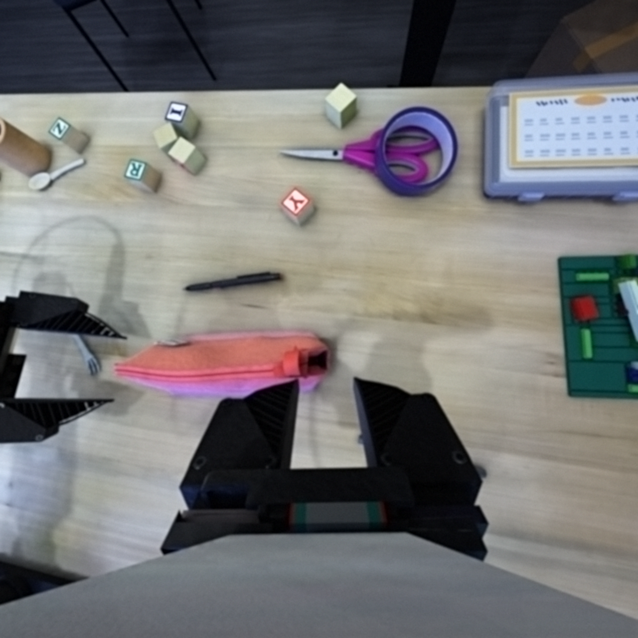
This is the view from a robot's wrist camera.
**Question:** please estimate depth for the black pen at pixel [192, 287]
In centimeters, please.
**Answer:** ~35.5 centimeters

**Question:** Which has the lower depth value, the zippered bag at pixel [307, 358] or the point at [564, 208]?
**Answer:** the zippered bag at pixel [307, 358]

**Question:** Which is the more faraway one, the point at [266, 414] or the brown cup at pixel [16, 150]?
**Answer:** the brown cup at pixel [16, 150]

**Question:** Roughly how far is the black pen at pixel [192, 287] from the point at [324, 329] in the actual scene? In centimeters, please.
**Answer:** ~18.7 centimeters

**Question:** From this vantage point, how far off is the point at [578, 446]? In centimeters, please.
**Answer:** ~28.8 centimeters

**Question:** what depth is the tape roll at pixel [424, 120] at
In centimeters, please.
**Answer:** ~31.9 centimeters

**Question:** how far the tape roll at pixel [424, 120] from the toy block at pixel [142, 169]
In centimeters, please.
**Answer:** ~37.3 centimeters

